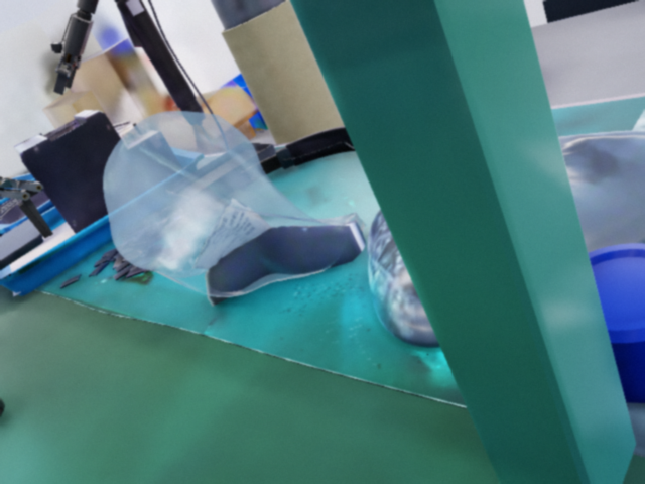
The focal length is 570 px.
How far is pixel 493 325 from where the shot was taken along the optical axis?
196mm

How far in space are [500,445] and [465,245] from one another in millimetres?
108

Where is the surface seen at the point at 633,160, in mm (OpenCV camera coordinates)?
(207, -54, 379)

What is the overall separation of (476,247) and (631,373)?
0.452 feet

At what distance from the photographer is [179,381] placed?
45.5cm

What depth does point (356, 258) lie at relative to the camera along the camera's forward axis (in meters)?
0.499

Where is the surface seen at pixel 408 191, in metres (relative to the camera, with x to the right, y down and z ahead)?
(0.027, -0.016, 0.182)

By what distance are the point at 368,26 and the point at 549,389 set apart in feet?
0.448

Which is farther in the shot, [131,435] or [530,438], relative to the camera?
[131,435]

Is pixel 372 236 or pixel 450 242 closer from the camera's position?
pixel 450 242

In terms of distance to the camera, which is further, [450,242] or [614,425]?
[614,425]

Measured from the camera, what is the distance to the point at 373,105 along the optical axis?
16.9 centimetres

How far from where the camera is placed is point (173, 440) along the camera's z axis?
1.299 feet

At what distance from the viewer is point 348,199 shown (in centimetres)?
61.4

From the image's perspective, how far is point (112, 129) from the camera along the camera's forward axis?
88.0 cm

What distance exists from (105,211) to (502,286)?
82.3 centimetres

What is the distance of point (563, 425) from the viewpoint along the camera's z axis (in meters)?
0.207
